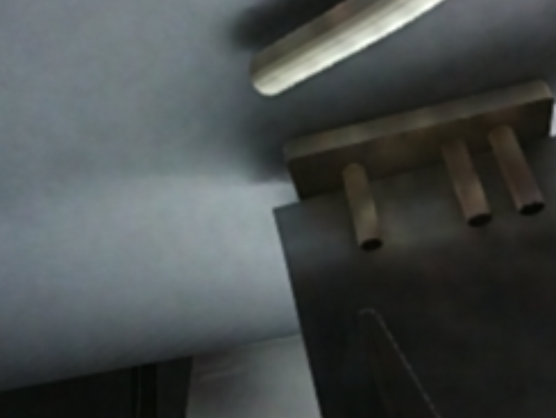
Which is nearer to the camera, would you say: the spot at pixel (507, 28) or the spot at pixel (137, 289)? the spot at pixel (507, 28)
Quick one: depth of the spot at pixel (323, 271)? 29.3 centimeters
The spot at pixel (409, 321) is less than 10 centimeters from camera, true? no
From the spot at pixel (137, 289), how far is the wooden peg stand at (380, 155)? 17.5 centimeters
What's the depth of the wooden peg stand at (380, 155) in this frame? 29.9 centimeters
Judging from the image, how far is the spot at pixel (409, 321) from the spot at pixel (398, 394)? 19.4 centimeters
